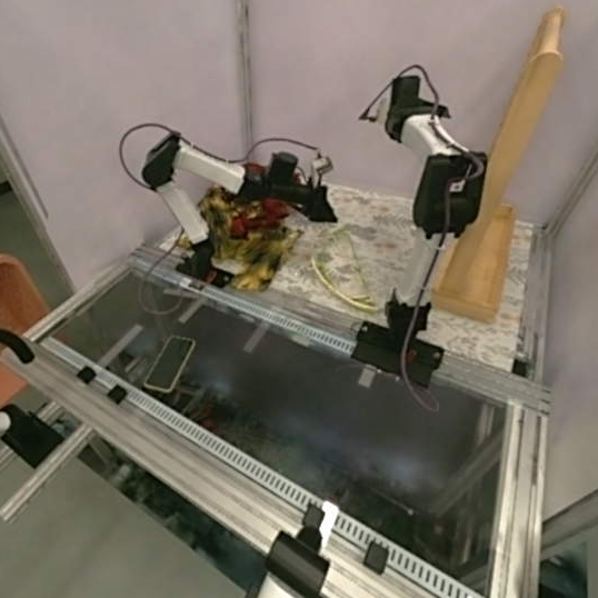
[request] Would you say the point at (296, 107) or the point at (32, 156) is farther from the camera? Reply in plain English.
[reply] Comparing how far the point at (296, 107) and the point at (32, 156) are from the camera, the farther is the point at (296, 107).
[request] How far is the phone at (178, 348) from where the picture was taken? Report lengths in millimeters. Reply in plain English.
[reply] As far as I can tell, the phone at (178, 348) is 910 mm from the camera.
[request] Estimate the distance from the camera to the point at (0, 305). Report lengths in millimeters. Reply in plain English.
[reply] The scene depth at the point at (0, 305) is 1123 mm.
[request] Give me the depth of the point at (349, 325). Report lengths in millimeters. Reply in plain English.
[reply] The range from the camera to the point at (349, 325) is 1028 mm.
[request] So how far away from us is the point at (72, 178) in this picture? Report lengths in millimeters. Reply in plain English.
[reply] The distance between the lens and the point at (72, 178) is 921 mm.
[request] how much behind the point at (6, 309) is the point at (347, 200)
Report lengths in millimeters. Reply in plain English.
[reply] The depth gap between the point at (6, 309) and the farther point at (347, 200) is 373 mm.
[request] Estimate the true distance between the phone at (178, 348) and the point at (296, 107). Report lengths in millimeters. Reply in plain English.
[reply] In the real scene, the phone at (178, 348) and the point at (296, 107) are separated by 1129 mm, point to point.
